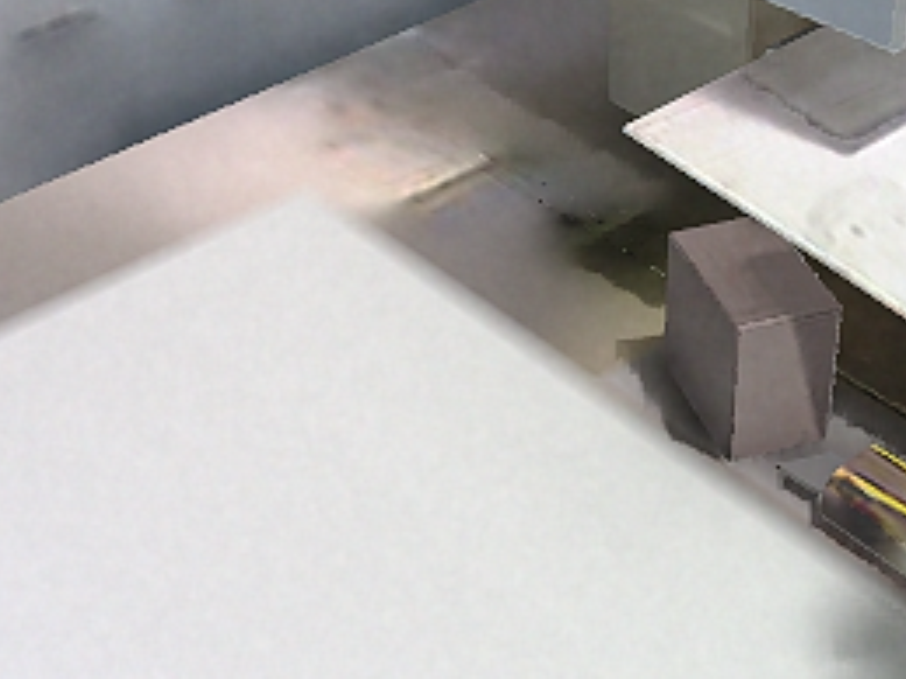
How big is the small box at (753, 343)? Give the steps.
Physical span ≈ 7.3 cm
Edges: (753, 217), (753, 454)
Apparent span = 454 - 217 = 237 px
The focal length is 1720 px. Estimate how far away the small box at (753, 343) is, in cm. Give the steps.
Distance from the camera = focal length × physical span / apparent span = 1720 × 7.3 / 237 = 53.0 cm
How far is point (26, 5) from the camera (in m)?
1.075
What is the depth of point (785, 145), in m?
0.566
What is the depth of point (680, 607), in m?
0.479
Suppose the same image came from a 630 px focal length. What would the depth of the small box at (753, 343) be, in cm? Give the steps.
Distance from the camera = focal length × physical span / apparent span = 630 × 7.3 / 237 = 19.4 cm
